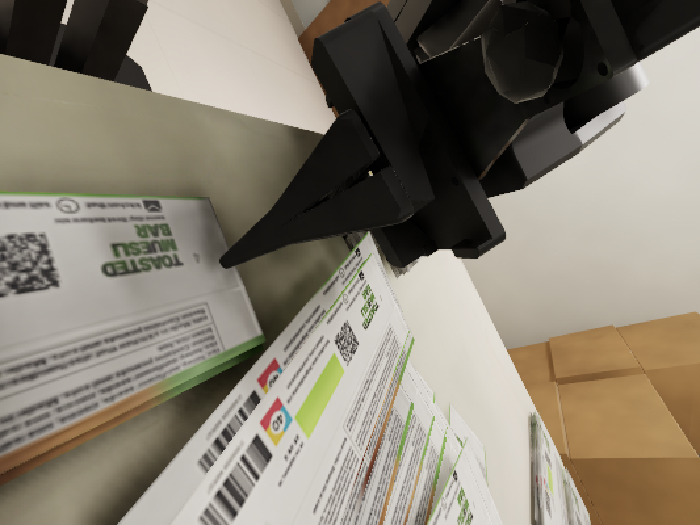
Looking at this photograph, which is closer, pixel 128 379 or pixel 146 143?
pixel 128 379

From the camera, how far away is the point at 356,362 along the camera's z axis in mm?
187

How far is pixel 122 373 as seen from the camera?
9.4 cm

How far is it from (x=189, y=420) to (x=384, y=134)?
0.14 metres

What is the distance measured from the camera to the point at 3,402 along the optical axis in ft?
0.23

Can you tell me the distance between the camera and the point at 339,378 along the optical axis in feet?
0.56

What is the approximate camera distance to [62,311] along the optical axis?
0.09m

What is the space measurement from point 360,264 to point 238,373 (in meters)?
0.11

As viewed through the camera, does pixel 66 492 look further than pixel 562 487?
No

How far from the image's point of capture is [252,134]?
9.13 inches

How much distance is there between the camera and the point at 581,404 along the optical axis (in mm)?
1411

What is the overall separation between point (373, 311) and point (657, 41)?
0.18 meters

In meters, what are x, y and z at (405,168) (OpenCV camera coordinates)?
(0.019, -0.034, 0.113)

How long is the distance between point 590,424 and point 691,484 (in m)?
0.28

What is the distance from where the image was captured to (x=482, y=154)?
11.0 cm

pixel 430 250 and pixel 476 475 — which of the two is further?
pixel 476 475

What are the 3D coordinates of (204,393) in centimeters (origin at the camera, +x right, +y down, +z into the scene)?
(-6.5, 5.8, 13.1)
